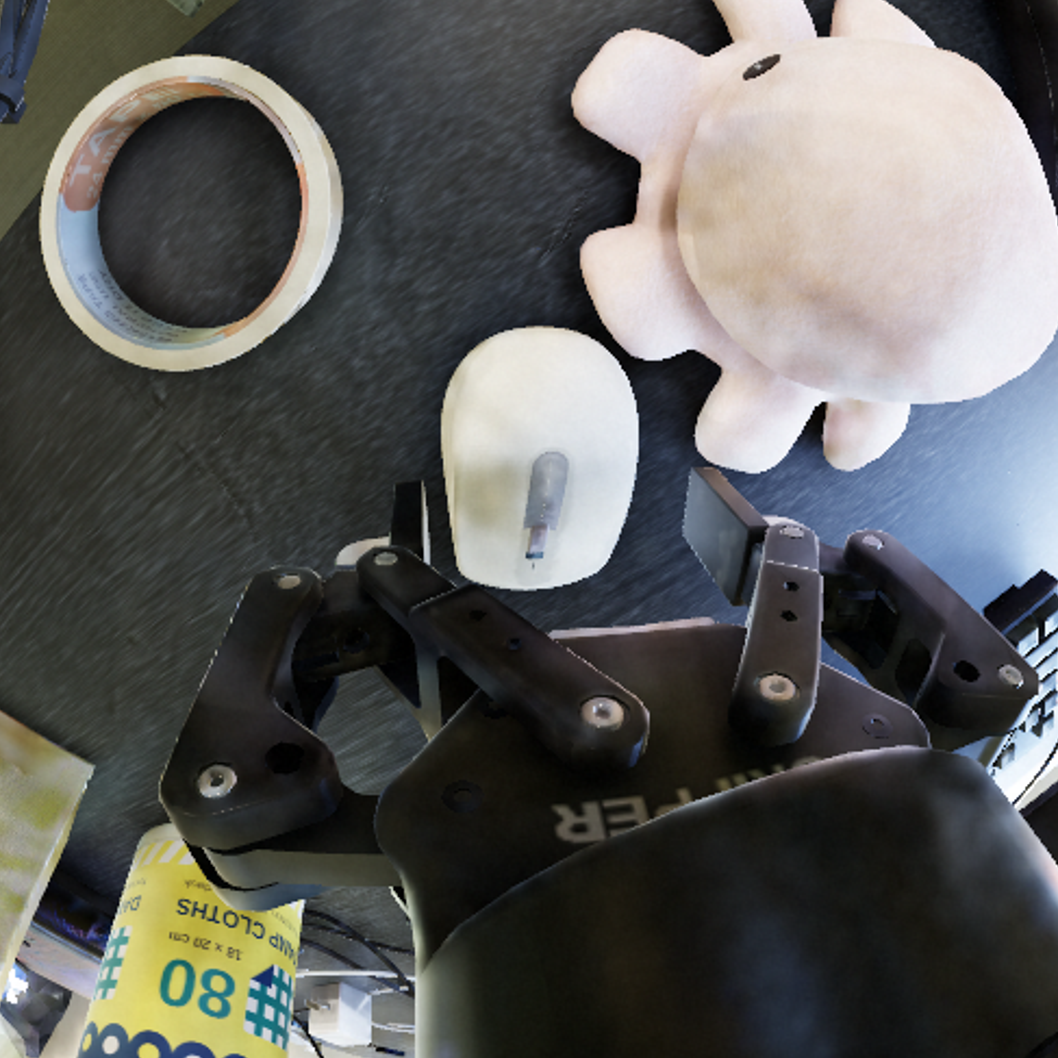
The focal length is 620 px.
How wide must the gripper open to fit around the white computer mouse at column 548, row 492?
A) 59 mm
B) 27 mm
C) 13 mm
A) 59 mm
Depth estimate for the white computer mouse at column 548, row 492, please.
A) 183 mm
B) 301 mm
A) 183 mm
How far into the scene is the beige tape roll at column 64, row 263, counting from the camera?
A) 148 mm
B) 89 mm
A) 148 mm
